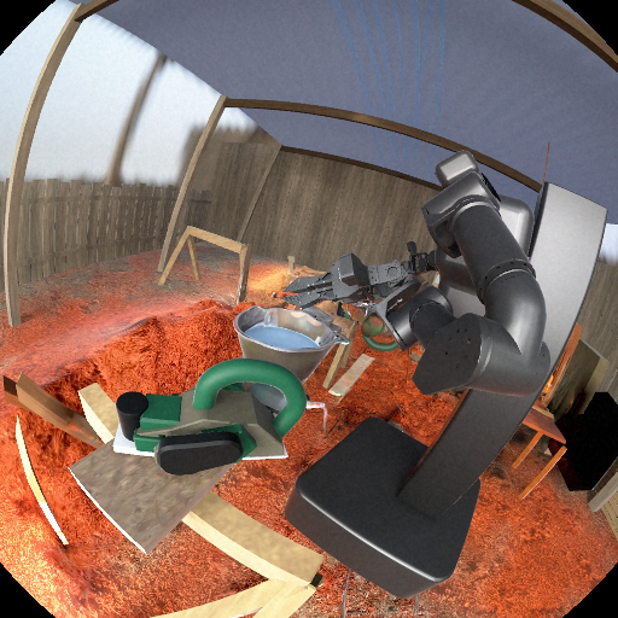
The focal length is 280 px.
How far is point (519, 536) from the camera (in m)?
0.777
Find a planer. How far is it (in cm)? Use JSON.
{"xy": [225, 410], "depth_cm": 35.2}
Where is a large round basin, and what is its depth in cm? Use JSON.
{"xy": [309, 336], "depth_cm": 73.4}
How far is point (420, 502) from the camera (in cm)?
68.9
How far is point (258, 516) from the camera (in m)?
0.869
